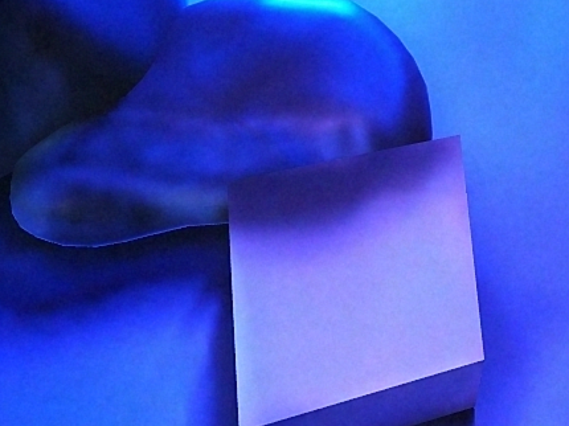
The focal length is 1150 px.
the box seen at [336, 339] camera depth (cm) = 38.5
pixel [368, 404] camera depth (cm) = 37.7
pixel [391, 307] camera depth (cm) = 39.2
pixel [279, 345] camera depth (cm) = 38.5
pixel [267, 211] camera depth (cm) = 42.1
